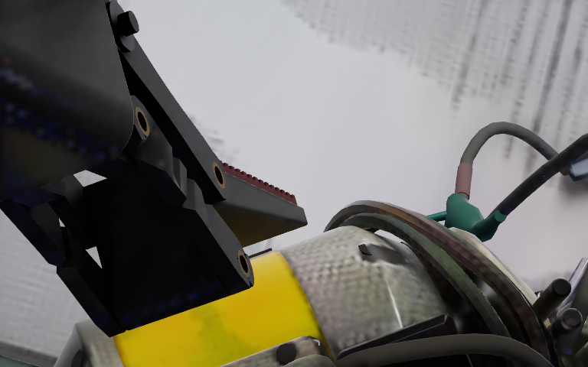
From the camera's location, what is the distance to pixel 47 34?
1.081 ft

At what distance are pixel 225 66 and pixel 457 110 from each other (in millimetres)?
110

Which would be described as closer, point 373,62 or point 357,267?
point 357,267

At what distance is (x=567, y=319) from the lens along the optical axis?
1.865ft

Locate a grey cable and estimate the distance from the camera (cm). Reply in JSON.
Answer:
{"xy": [460, 202], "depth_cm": 83.6}

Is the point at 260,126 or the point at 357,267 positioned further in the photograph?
the point at 260,126

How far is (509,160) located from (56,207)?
52.9 centimetres

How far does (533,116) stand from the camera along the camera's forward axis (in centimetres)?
92.2

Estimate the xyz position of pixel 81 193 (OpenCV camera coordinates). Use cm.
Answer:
(-4.5, 0.2, 41.7)

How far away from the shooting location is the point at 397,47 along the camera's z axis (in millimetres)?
928

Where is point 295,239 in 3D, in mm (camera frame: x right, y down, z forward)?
(1, 26, 904)

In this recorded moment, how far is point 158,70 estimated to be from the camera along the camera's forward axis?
921 mm

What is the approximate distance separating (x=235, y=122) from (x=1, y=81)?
0.608 m

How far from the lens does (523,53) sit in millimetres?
930

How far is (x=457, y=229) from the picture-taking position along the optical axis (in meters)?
0.635

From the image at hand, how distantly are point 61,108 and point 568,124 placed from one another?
24.18 inches

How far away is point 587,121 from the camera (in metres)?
0.923
